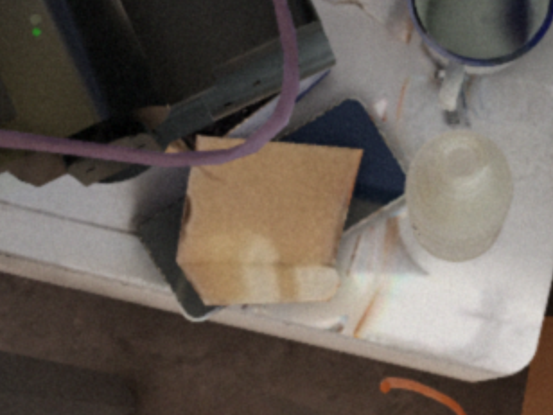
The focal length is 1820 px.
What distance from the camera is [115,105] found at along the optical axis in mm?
685

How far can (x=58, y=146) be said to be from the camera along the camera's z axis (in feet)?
2.225

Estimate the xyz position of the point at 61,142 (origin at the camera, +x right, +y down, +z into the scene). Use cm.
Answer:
(-7.9, -2.4, 67.9)

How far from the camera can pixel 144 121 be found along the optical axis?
0.711 m

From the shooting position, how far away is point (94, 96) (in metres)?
0.684

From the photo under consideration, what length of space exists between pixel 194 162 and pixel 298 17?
0.093m

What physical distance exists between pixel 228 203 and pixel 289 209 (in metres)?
0.040

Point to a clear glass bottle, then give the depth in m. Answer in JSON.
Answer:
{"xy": [462, 182], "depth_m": 0.909}

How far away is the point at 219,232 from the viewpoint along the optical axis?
1.115m

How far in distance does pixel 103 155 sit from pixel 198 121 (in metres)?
0.098

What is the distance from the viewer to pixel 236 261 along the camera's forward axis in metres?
1.121

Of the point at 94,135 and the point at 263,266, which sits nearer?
the point at 94,135

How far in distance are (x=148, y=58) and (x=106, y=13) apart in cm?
4.9

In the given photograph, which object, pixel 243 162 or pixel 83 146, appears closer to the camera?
pixel 83 146

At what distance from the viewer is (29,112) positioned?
0.685m

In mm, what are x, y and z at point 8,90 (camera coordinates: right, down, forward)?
(-100, -43, 686)

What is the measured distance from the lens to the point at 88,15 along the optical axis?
69.3 centimetres

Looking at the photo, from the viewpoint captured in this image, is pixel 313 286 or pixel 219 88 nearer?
pixel 219 88
